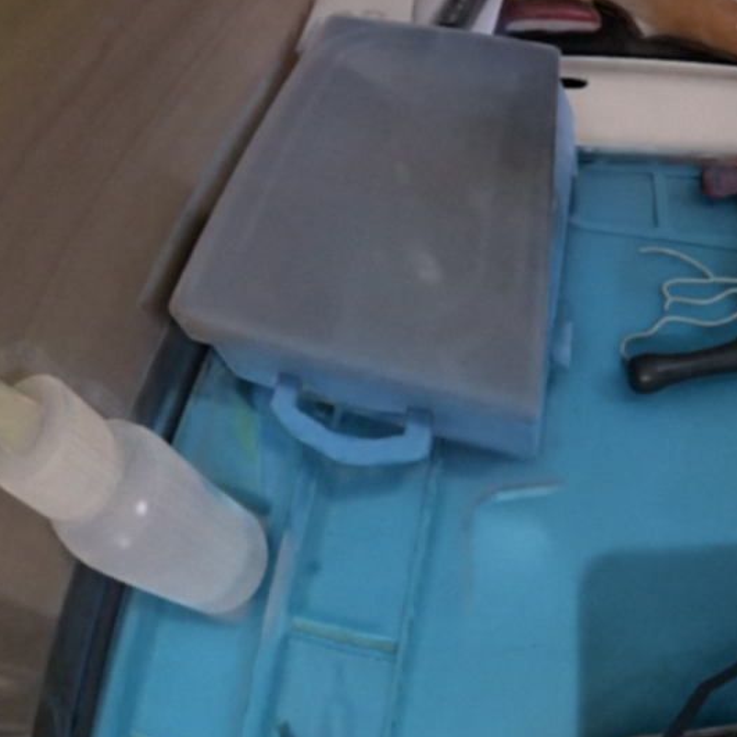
Distance between the spot at (264, 558) and the blue parts box seen at (523, 443) please
Reply in plain English.
Somewhere around 8.5 cm.
Distance between the spot at (546, 601) and the spot at (356, 385) please
Reply in plain English.
Somewhere around 8.3 cm.
Distance between the spot at (310, 733) and the spot at (314, 533) please
Reply in plain English.
Somewhere around 6.2 cm.
Distance between the spot at (651, 165) and the spot at (387, 299) please
Reply in plain English.
Somewhere around 14.7 cm.
From this vantage point, how far off is the blue parts box seen at (523, 443)? Reply in plain English.
Somewhere near 16.7 cm.
What distance separates the spot at (314, 533) from the camera? Reply in plain English.
18.1 cm.
